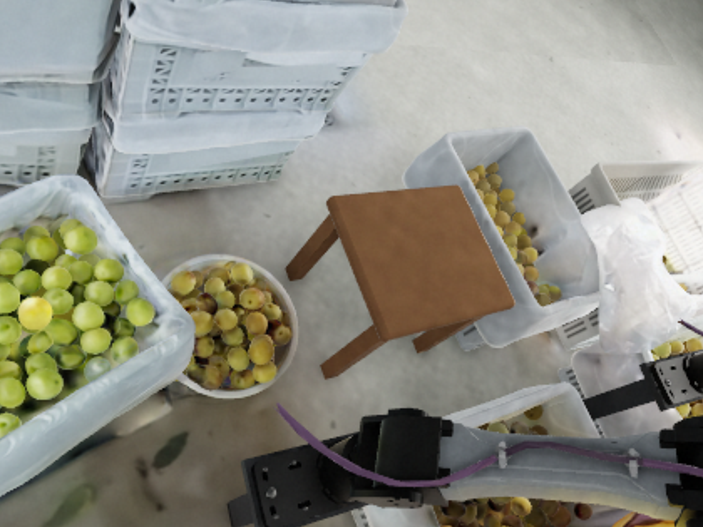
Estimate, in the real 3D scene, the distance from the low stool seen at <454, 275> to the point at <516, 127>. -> ~49.7 centimetres
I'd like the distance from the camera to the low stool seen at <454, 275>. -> ~103.3 centimetres
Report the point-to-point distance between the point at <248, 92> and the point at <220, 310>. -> ~35.6 centimetres
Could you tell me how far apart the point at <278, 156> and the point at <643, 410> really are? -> ~90.9 centimetres
